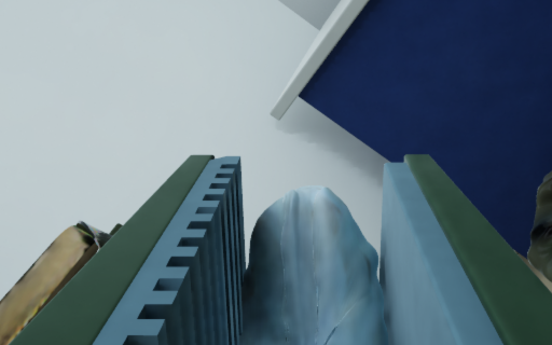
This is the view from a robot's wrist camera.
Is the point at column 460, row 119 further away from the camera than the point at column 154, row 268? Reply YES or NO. YES
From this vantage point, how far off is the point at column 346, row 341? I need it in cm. 6.8
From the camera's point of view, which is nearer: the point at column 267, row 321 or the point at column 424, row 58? point at column 267, row 321
